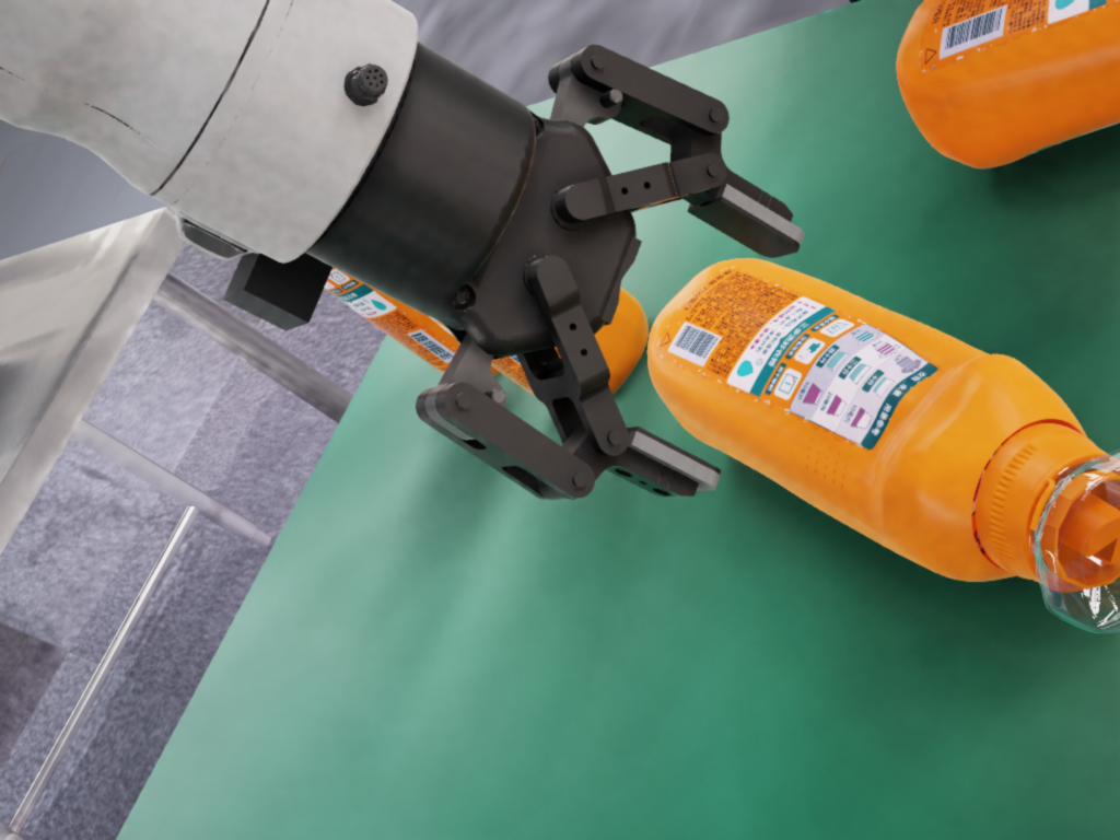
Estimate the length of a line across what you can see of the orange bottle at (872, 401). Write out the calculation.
True span: about 8.5 cm
Opposite edges: (816, 507), (916, 320)
Span in the image = sqrt((916 - 816)^2 + (507 - 320)^2) = 212 px
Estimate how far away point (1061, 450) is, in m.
0.577
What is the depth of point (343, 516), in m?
1.107
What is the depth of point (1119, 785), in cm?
55.2
